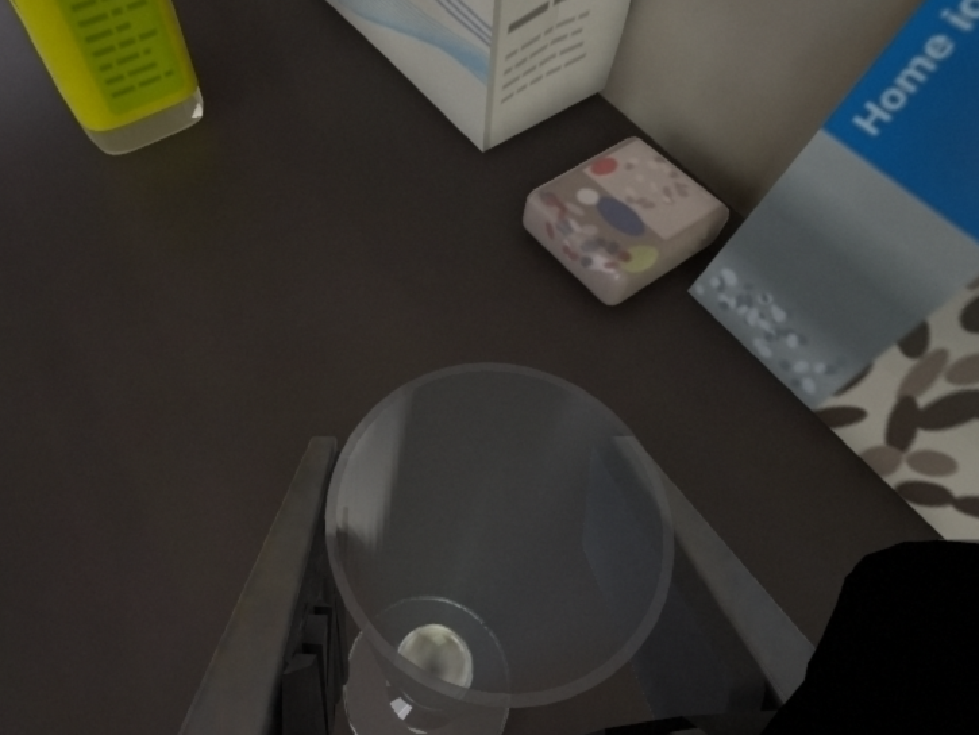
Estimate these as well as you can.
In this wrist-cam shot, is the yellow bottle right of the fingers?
No
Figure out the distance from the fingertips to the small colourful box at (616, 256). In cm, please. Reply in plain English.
Straight-line range from the fingertips to the small colourful box: 15.5 cm.
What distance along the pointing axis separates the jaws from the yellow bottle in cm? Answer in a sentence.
The approach-axis offset between the TCP and the yellow bottle is 18.3 cm.
